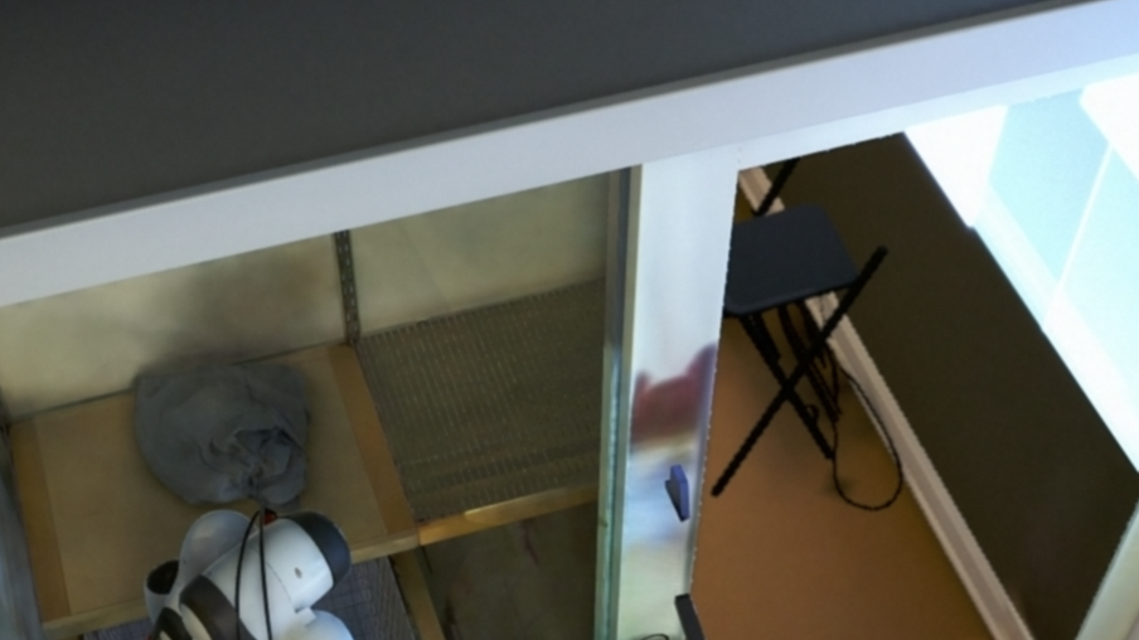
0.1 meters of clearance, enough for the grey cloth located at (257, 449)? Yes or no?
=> No
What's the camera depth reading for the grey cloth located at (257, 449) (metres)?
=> 2.69
